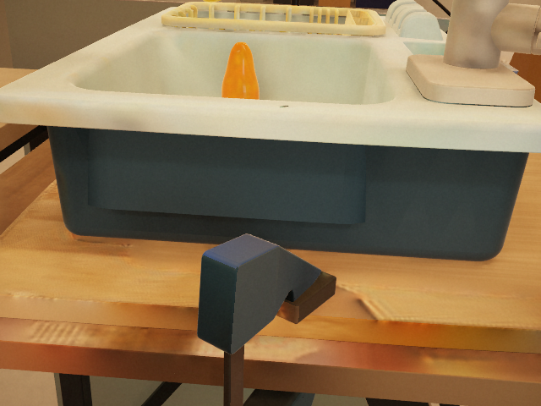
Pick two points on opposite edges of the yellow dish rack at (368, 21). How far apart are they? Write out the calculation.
True size ≈ 18.0 cm
Edge pixels: (165, 13), (384, 23)
Size in the image = √((384 − 165)² + (23 − 13)²) = 219 px
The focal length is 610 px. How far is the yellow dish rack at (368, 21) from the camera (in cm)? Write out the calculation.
Depth = focal length × true size ÷ size in the image = 610 × 18.0 ÷ 219 = 50.1 cm
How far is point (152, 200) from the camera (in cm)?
30.5
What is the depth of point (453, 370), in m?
0.256
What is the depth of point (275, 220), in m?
0.309
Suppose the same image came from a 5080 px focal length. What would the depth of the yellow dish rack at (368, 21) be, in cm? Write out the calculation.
Depth = focal length × true size ÷ size in the image = 5080 × 18.0 ÷ 219 = 417.5 cm
